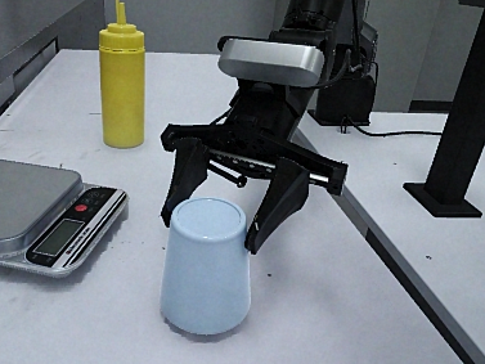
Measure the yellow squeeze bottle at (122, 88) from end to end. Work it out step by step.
Real size ≈ 14.2 cm
Endpoints: (122, 51), (122, 149)
Size in pixels = 149 - 51 = 98 px
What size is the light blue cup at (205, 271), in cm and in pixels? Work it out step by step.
Real size ≈ 10.2 cm
Endpoints: (205, 196), (205, 334)
Size in pixels = 334 - 196 = 138 px
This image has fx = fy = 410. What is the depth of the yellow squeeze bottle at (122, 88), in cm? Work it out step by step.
Distance = focal length * real size / size in pixels = 410 * 14.2 / 98 = 59.4 cm
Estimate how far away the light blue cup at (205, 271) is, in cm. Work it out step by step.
Distance = focal length * real size / size in pixels = 410 * 10.2 / 138 = 30.3 cm
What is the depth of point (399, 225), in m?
0.470
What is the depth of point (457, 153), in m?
0.476
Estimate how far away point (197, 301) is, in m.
0.296
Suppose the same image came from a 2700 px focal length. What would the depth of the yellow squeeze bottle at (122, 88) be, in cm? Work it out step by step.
Distance = focal length * real size / size in pixels = 2700 * 14.2 / 98 = 391.2 cm
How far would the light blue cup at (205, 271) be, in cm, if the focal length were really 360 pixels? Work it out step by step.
Distance = focal length * real size / size in pixels = 360 * 10.2 / 138 = 26.6 cm
